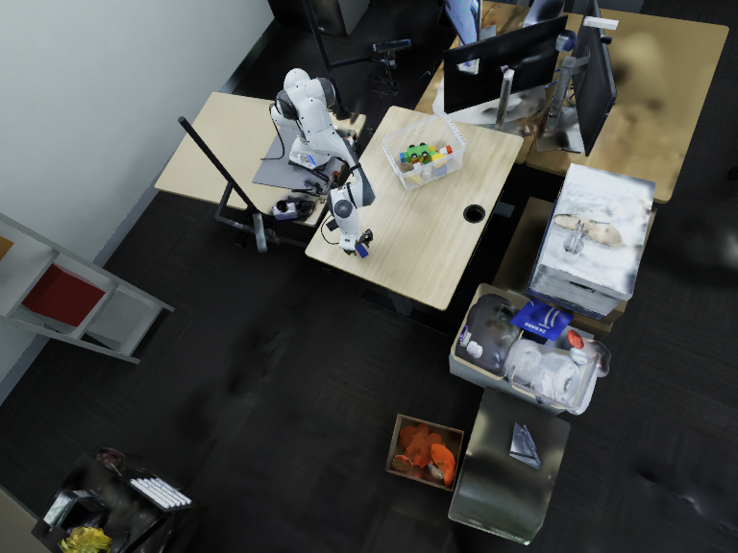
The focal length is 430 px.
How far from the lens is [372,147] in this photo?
82.37 inches

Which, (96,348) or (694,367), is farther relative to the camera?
(96,348)

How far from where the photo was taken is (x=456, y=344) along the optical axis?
78.93 inches

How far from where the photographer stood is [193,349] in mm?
2836

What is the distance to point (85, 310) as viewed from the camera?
242.6 centimetres

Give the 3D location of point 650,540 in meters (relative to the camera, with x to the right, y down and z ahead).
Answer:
(1.319, 1.238, 2.009)

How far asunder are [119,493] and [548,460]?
82.46 inches

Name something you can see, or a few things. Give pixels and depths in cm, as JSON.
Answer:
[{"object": "white box", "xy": [547, 290], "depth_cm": 174.7}]

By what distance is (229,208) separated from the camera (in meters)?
3.252

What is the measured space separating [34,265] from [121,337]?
0.805m

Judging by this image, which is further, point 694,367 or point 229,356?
point 229,356

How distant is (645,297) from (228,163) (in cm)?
246.8

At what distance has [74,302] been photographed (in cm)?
235.0

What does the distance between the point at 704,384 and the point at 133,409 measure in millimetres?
3312

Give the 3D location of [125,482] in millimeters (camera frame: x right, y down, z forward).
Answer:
(-1227, 1038, 2156)

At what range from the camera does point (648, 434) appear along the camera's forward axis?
2177 mm

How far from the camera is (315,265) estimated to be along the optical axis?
292.0 centimetres

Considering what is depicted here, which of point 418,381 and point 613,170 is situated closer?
point 613,170
